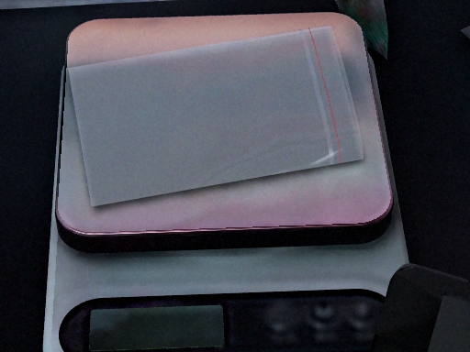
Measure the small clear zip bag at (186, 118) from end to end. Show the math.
Real span ≈ 10.9 cm
Opposite edges: (79, 137), (350, 90)
Span in pixels = √((350 - 79)² + (137 - 90)²) = 275 px
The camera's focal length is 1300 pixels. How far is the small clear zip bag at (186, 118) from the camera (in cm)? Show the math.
Distance from the camera = focal length × real span / span in pixels = 1300 × 10.9 / 275 = 51.5 cm
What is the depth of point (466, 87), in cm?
57.7
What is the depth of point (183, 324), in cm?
46.7
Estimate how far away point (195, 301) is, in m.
0.475
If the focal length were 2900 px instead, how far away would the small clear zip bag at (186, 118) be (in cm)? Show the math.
Distance from the camera = focal length × real span / span in pixels = 2900 × 10.9 / 275 = 114.9 cm
